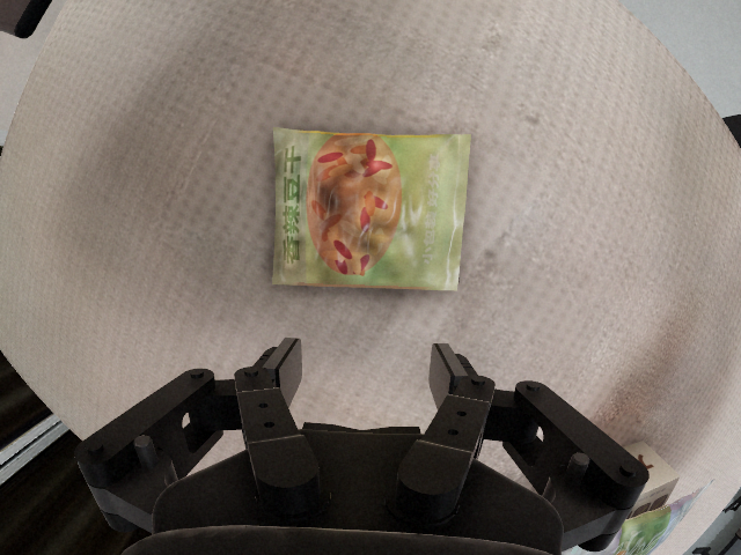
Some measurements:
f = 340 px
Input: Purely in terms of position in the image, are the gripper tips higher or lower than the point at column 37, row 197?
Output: Lower
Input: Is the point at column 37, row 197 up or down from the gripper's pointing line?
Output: Up
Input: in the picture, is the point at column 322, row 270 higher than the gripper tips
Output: Yes
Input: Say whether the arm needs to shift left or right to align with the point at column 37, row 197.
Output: Left
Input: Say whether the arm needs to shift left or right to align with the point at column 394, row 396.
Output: Right
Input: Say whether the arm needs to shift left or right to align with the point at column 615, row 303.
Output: Right
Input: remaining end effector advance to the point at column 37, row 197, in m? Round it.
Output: About 0.05 m
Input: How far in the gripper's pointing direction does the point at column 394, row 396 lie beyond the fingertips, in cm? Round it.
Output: About 5 cm
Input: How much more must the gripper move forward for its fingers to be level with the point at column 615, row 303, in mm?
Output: About 52 mm
